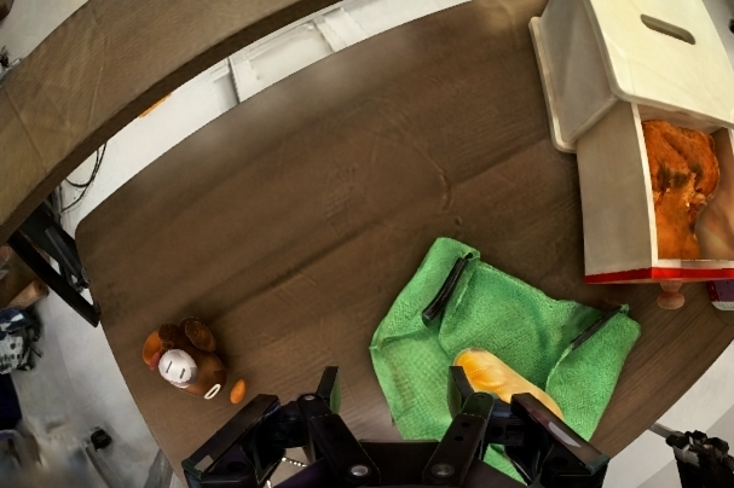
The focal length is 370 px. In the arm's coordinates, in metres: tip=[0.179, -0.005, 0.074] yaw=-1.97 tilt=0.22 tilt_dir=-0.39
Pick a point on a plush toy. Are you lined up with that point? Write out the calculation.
Plush toy: at (191, 333)
Spot straight below the gripper: (392, 360)
Offset right in the image ≈ -0.137 m
Offset up in the image ≈ 0.019 m
Image right, in the arm's axes = (cos(yaw), sin(yaw)) = (cos(-1.97), sin(-1.97)) = (-0.389, -0.921)
Image up, in the arm's axes = (-sin(yaw), cos(yaw)) = (0.921, -0.389)
Move = offset right · image right + offset up · image up = -0.137 · (-0.389, -0.921) + 0.019 · (0.921, -0.389) = (0.071, 0.119) m
New position = tip + move = (0.179, -0.005) + (0.071, 0.119) = (0.250, 0.114) m
Length of the move = √(0.071² + 0.119²) = 0.139 m
Lined up (within 0.02 m)? 0.139 ≥ 0.02, so no
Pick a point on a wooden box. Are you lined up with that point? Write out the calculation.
Wooden box: at (629, 74)
Spot straight below the gripper: (392, 360)
Offset right in the image ≈ 0.151 m
Offset up in the image ≈ 0.183 m
Image right, in the arm's axes = (cos(yaw), sin(yaw)) = (cos(-1.97), sin(-1.97)) = (-0.389, -0.921)
Image up, in the arm's axes = (-sin(yaw), cos(yaw)) = (0.921, -0.389)
Move = offset right · image right + offset up · image up = 0.151 · (-0.389, -0.921) + 0.183 · (0.921, -0.389) = (0.110, -0.210) m
New position = tip + move = (0.179, -0.005) + (0.110, -0.210) = (0.289, -0.215) m
Length of the move = √(0.110² + (-0.210)²) = 0.237 m
Lined up (within 0.02 m)? 0.237 ≥ 0.02, so no
